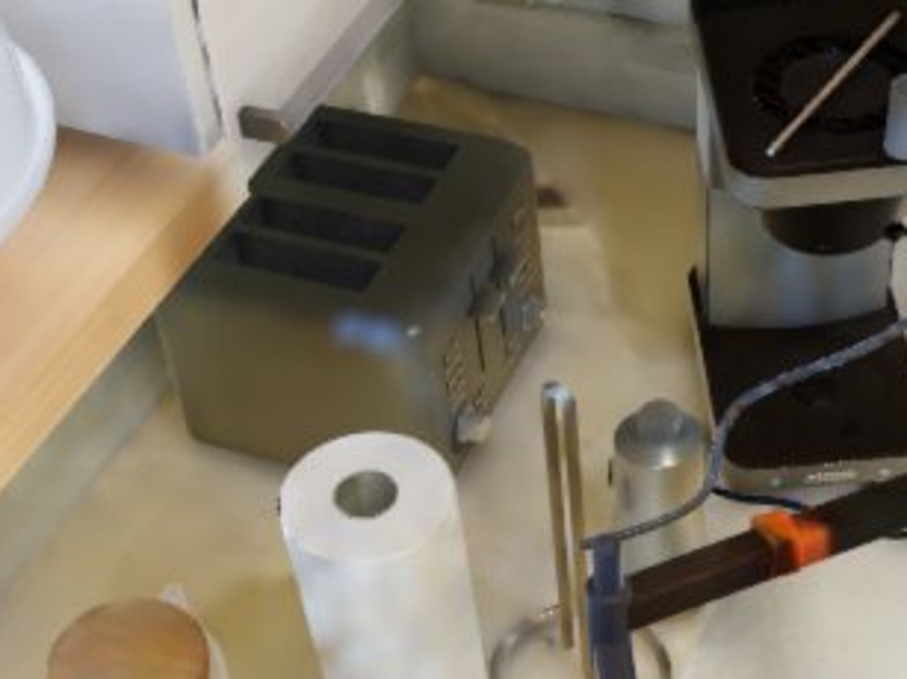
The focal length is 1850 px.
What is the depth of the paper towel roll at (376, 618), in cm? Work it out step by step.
Real size ≈ 11.2 cm
Edge pixels: (313, 634), (472, 594)
Apparent size = √((472 - 313)² + (634 - 594)²) = 164 px
Distance = focal length × real size / apparent size = 1850 × 11.2 / 164 = 126.3 cm
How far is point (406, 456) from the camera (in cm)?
122.6
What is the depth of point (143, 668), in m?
1.223
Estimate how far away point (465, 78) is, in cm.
196.1
